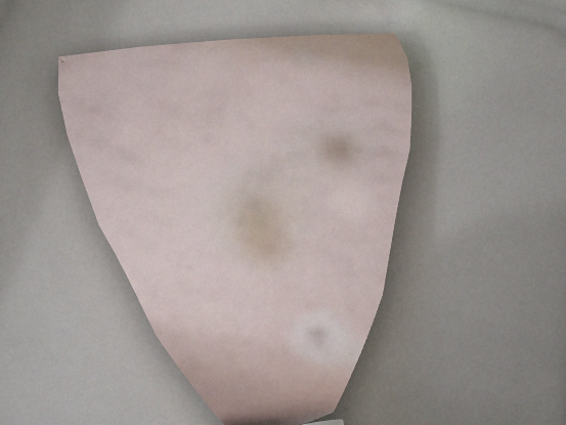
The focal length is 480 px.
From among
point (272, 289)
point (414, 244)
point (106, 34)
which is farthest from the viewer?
point (106, 34)

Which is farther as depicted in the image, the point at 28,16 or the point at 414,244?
the point at 28,16

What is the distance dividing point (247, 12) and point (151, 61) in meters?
0.047

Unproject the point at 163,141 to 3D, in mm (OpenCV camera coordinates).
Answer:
(-41, -24, 163)

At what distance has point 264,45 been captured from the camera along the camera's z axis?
18.3 cm

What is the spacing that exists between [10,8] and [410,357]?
0.203 m

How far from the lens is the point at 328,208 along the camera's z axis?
6.16 inches

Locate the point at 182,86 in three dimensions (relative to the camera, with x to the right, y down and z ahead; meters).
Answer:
(-0.036, -0.045, 0.173)

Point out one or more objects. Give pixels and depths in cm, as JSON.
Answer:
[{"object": "spatula", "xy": [261, 322], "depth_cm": 14.0}]

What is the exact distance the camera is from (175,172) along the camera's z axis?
15.8 centimetres

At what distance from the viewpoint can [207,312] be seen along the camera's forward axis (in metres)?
0.139

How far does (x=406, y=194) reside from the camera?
17.7 centimetres

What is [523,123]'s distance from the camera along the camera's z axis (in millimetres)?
190

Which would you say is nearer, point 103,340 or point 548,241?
point 103,340

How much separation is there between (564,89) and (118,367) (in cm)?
19.3

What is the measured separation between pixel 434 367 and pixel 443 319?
16mm

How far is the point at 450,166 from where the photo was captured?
18.2cm

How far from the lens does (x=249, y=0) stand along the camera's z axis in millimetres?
201
